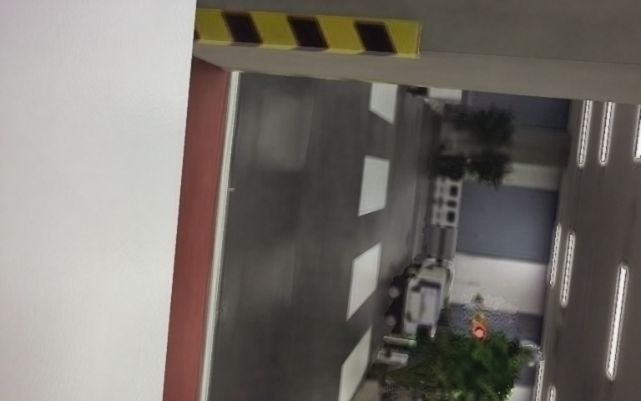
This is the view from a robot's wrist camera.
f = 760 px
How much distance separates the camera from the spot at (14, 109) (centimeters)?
Around 32.1 cm.
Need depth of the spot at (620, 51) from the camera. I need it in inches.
Roughly 74.5 in from the viewpoint.
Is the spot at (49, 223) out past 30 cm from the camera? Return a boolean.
True
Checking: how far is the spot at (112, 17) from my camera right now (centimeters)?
About 39.2 cm.
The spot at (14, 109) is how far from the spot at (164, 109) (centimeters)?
Approximately 15.1 cm.
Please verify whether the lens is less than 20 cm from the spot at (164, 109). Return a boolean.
False
